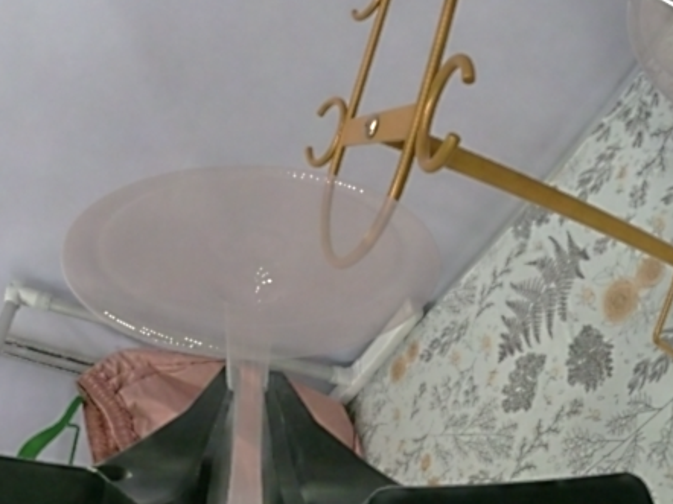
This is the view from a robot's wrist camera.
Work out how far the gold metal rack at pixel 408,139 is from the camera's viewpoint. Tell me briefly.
I'd say 175 millimeters.
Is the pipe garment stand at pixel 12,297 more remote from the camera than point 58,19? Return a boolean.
True
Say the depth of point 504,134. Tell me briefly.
About 611 millimeters from the camera.
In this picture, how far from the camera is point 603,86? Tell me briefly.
I'd say 567 millimeters.
